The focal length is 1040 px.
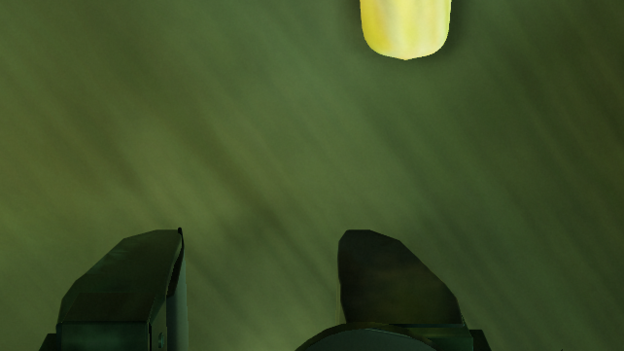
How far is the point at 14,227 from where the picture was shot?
0.738 feet

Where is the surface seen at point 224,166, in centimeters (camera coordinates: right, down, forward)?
(-2.0, -0.2, 23.1)

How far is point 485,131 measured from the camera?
0.24m

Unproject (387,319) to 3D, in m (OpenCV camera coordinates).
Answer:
(0.012, 0.022, 0.159)

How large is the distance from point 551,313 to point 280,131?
3.22 inches

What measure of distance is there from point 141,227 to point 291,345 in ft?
0.15

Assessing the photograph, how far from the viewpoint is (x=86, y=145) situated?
8.82 inches

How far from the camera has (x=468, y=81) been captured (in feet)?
0.78

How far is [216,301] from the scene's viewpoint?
23.7 cm

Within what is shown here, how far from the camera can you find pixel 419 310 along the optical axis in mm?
163

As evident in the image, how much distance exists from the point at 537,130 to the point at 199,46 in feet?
0.26

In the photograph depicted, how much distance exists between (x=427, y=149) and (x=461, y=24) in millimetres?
29

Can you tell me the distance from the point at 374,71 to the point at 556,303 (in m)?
0.07

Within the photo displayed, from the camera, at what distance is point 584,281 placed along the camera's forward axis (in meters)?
0.25

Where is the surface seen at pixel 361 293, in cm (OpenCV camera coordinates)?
(0.8, 1.9, 16.9)

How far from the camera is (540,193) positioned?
24.6cm

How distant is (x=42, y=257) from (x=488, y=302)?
4.15 inches

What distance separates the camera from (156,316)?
6.25 inches
